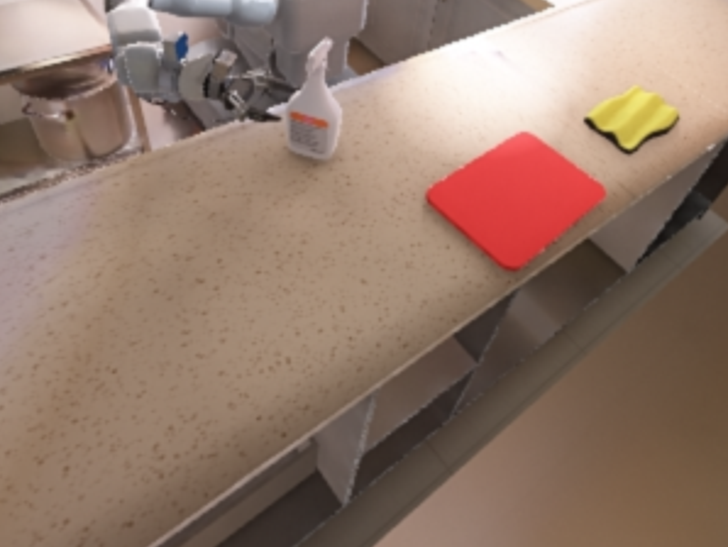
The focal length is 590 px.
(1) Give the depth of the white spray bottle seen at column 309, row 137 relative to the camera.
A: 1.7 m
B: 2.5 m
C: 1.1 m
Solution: C
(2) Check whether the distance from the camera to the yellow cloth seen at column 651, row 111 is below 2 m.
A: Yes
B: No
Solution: A
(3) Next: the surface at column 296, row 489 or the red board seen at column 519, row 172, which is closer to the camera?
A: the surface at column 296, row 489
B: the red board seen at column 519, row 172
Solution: B
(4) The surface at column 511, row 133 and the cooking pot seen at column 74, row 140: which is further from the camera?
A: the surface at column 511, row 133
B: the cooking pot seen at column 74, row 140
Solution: B
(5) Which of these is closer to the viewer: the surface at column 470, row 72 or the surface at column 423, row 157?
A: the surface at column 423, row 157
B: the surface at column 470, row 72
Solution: A
